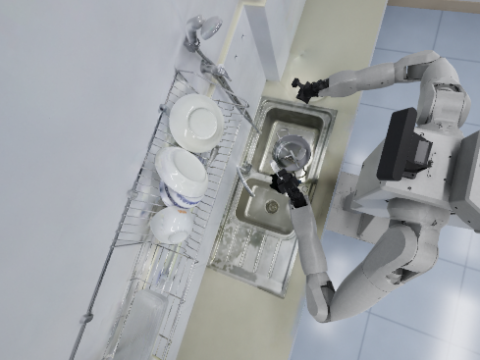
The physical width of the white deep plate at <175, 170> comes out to 0.20 meters.
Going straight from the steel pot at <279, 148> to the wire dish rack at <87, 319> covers 1.37 meters.
